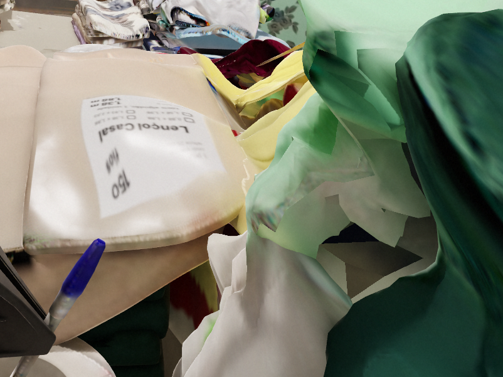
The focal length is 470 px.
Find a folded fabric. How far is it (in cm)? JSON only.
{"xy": [119, 17], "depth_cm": 119.3}
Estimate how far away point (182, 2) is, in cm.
111.6
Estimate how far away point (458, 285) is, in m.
0.150
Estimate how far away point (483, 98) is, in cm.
13.0
